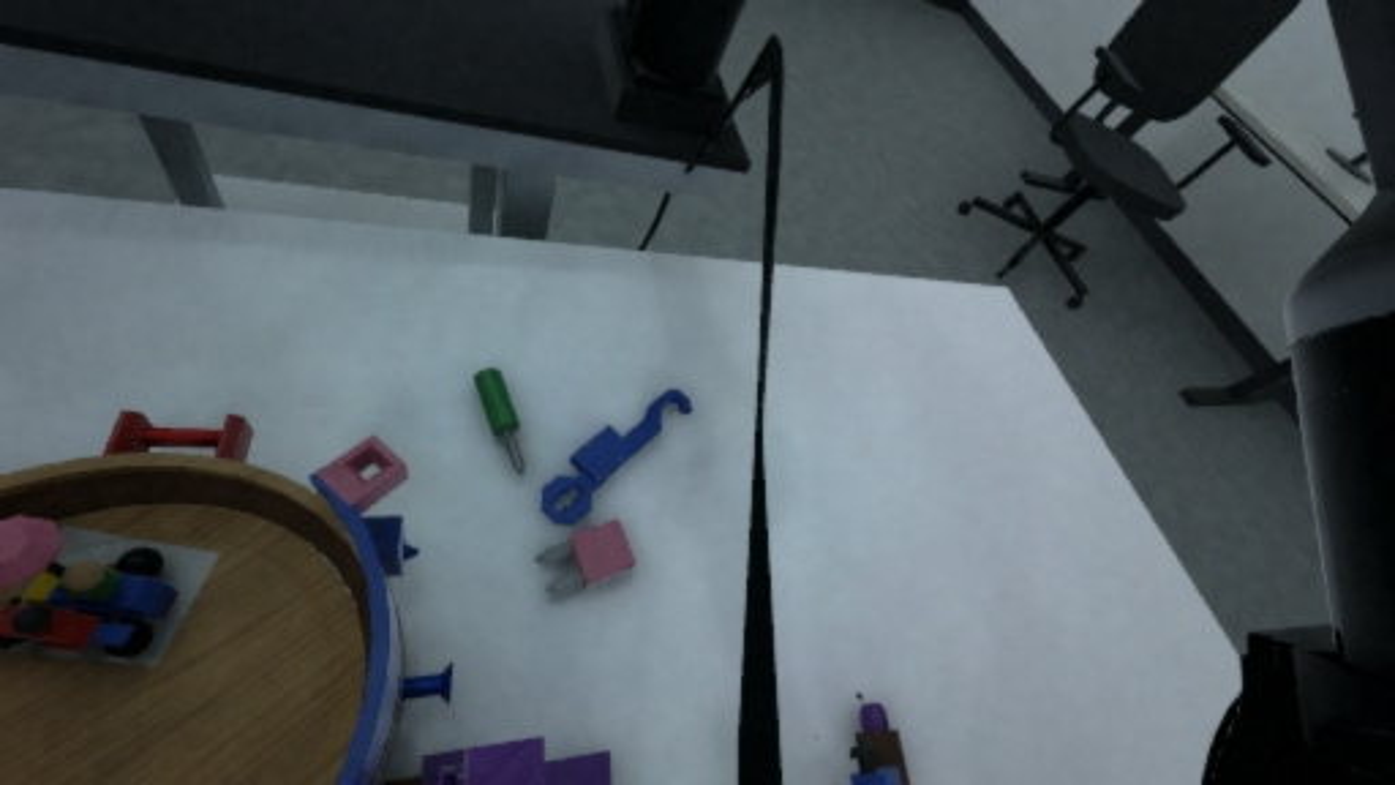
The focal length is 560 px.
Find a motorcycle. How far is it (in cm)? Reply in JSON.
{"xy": [69, 614], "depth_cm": 18.9}
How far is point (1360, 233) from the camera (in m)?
0.081
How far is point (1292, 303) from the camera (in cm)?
8.9
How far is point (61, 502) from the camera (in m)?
0.216
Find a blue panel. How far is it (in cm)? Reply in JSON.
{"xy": [336, 478], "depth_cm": 19.6}
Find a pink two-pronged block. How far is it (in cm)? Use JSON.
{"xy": [587, 551], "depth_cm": 32.4}
